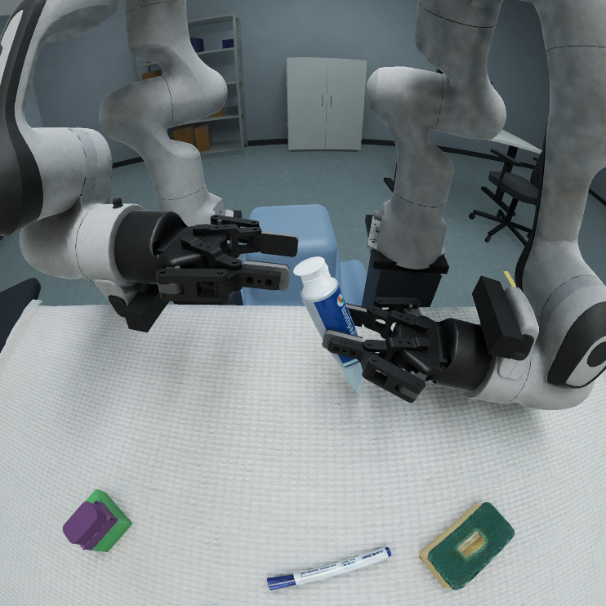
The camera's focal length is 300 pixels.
**Question:** Depth comparison between the surface at x=594, y=406 and the purple toy block at pixel x=77, y=527: which is farther?
**Answer:** The surface at x=594, y=406.

**Question:** How far does the toothpaste tube at pixel x=315, y=299 lie from the point of view of this shot?
**Answer:** 0.274 m.

**Question:** Is the surface at x=449, y=11 in front of the surface at x=599, y=314, as seen from the camera? Yes or no?
**Answer:** No.

**Question:** distance from camera to the surface at x=242, y=385?
**Answer:** 0.423 m.

**Question:** Give me the depth of the surface at x=95, y=352.
**Answer:** 0.455 m.

**Question:** which is deeper the surface at x=470, y=566 or the surface at x=431, y=78
**Answer:** The surface at x=431, y=78.

**Question:** Calculate the distance from the purple toy block at pixel x=77, y=527 to the toothpaste tube at pixel x=315, y=299.
**Answer:** 0.369 m.

